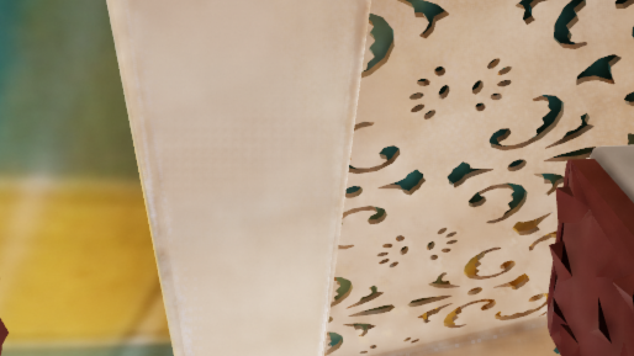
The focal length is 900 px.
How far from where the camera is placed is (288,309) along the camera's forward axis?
0.084 metres

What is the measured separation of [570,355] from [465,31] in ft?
0.183

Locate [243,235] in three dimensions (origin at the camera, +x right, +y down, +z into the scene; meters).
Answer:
(-0.006, 0.005, 0.071)

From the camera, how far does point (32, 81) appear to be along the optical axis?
10.7cm

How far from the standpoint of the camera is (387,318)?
0.185 meters

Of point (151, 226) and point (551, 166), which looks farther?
point (551, 166)

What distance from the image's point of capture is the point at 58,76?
4.23 inches

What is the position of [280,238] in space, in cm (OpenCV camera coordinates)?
(-0.3, 0.5, 7.3)

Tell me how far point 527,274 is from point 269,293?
11.4cm

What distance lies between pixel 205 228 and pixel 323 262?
0.044 ft

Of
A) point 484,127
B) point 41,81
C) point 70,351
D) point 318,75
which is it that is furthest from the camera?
point 70,351

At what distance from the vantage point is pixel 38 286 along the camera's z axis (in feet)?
0.474

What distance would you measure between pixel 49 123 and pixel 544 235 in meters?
0.102

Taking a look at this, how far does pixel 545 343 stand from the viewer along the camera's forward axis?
8.17 inches

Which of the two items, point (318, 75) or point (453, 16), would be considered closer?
point (318, 75)

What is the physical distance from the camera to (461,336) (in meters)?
0.204

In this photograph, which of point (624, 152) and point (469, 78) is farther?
point (469, 78)

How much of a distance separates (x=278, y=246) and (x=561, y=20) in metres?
0.067

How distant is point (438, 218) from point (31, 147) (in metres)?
0.071

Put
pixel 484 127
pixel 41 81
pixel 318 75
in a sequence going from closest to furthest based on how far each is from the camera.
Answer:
pixel 318 75 → pixel 41 81 → pixel 484 127

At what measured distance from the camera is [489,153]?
5.60 inches

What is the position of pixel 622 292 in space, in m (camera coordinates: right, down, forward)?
(0.021, 0.008, 0.061)

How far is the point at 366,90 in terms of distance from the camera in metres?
0.122
